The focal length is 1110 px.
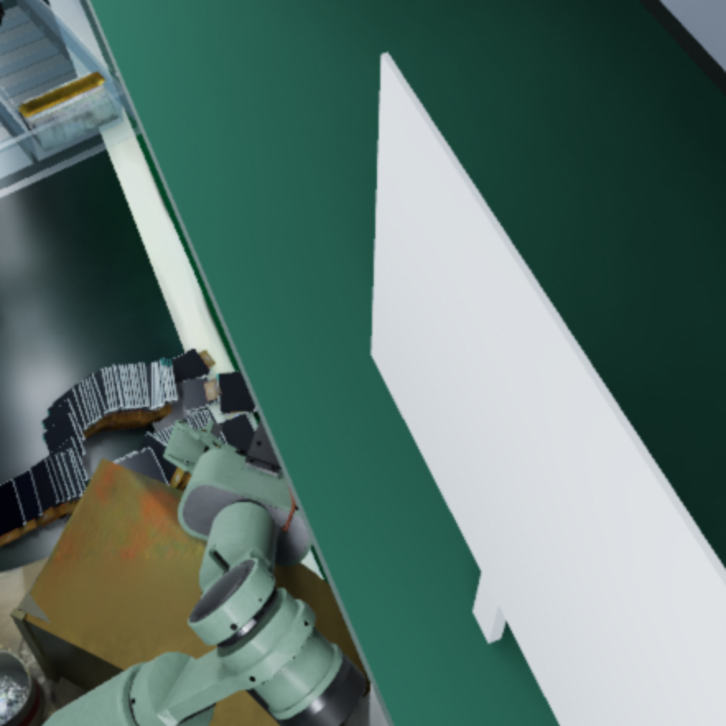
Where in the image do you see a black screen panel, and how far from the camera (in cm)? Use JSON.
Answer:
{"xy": [4, 502], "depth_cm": 121.7}

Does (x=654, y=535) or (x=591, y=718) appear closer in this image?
(x=654, y=535)

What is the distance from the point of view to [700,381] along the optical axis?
0.726 m

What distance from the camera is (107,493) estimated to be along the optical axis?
1.037 m

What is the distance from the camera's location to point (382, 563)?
647mm

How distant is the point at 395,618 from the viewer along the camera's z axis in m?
0.628

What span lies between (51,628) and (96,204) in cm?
69.0

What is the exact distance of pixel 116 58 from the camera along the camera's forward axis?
90.9 cm

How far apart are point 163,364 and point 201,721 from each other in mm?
633

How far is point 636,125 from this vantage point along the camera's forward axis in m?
0.869

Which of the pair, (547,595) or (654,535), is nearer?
(654,535)

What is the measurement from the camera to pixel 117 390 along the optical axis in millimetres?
1275

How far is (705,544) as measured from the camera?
34.4 cm

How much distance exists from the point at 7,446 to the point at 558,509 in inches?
37.61

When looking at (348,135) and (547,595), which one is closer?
(547,595)

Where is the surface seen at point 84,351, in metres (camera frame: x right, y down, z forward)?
(-0.339, -0.014, 1.350)

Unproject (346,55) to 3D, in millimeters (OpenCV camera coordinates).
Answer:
(-14, -255, 915)

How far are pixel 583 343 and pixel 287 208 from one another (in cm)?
23.6
